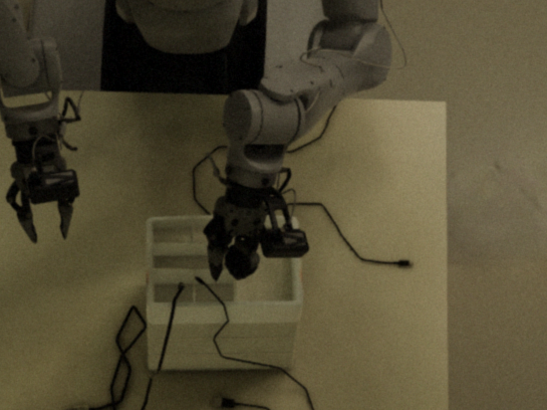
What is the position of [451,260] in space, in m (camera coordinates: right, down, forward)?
(0.367, 0.114, 4.211)

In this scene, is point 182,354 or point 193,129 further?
point 193,129

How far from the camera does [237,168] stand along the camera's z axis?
2.926m

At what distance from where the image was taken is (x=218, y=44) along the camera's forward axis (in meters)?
3.506

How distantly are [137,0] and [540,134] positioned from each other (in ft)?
4.123

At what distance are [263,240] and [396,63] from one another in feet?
5.152

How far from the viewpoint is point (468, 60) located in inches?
173.95

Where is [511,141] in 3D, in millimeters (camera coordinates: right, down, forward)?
(505, -134, 4338)

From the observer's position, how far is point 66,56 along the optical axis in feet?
12.984

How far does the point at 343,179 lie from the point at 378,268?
0.170m

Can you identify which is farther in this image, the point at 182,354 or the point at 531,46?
the point at 531,46

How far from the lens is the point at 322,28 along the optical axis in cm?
317.1

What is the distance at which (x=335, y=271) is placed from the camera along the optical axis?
336.0cm

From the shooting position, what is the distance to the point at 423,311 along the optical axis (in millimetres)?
3337

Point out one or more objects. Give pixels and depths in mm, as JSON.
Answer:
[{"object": "thin black cable", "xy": [222, 401], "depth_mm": 3242}]

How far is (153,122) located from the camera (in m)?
3.461

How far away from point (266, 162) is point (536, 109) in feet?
5.111
